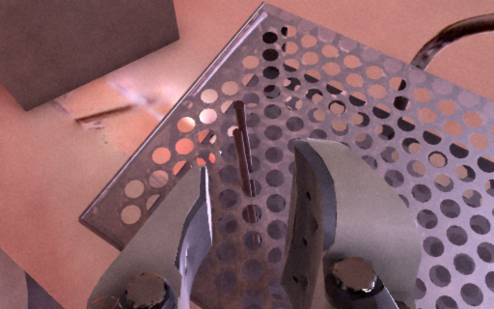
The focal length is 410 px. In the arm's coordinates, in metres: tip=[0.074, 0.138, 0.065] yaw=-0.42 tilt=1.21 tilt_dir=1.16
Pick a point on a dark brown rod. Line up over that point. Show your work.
Dark brown rod: pixel (244, 169)
Going straight down, the gripper lands at: (251, 257)
Error right in the image ~ 0.000 m
Error up in the image ~ 0.011 m
Image right, in the arm's axes = (cos(yaw), sin(yaw)) = (cos(-0.42), sin(-0.42)) = (0.913, -0.408)
Image up, in the arm's axes = (-sin(yaw), cos(yaw)) = (0.408, 0.913)
Move = error right * image right + error up * image up = 0.000 * (0.913, -0.408) + 0.011 * (0.408, 0.913) = (0.004, 0.010) m
New position = tip + move = (0.074, 0.138) + (0.004, 0.010) = (0.078, 0.148) m
Length of the move = sqrt(0.004**2 + 0.010**2) = 0.011 m
Already lined up (within 0.02 m)? 0.011 < 0.02, so yes
